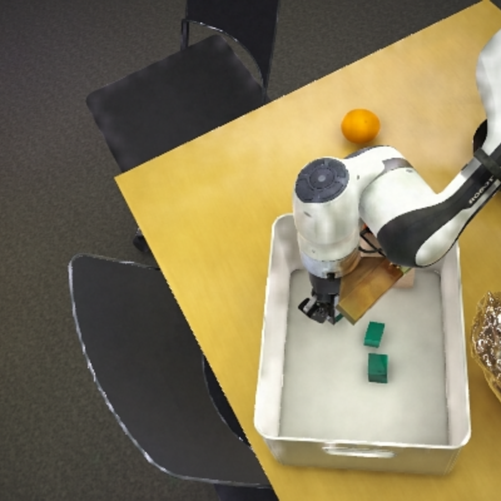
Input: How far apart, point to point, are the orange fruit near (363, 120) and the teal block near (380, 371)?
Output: 0.5m
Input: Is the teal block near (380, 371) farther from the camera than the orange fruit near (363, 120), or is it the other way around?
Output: The orange fruit
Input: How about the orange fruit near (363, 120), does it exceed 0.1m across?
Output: No
